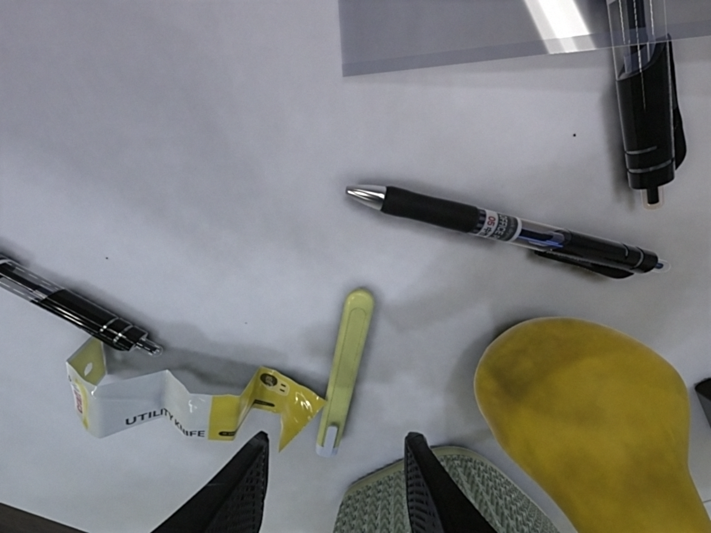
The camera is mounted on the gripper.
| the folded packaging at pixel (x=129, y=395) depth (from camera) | 11.6 centimeters. |
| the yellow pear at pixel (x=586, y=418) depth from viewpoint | 8.2 centimeters. |
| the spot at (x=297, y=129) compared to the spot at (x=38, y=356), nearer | The spot at (x=297, y=129). |
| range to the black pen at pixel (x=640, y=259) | 10.2 centimeters. |
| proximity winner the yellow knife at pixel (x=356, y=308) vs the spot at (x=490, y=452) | The yellow knife at pixel (x=356, y=308). |
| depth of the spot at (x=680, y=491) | 7.1 centimeters. |
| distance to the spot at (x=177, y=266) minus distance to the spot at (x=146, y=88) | 2.9 centimeters. |
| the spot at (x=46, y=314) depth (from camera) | 12.9 centimeters. |
